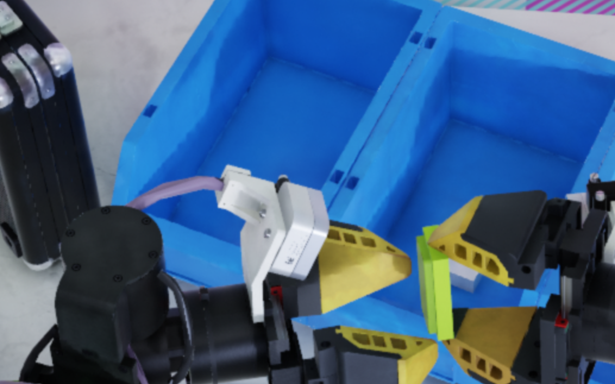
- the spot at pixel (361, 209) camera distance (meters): 1.36
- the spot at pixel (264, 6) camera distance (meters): 1.50
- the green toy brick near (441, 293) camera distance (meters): 1.17
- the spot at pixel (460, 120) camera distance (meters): 1.50
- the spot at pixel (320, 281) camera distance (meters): 1.23
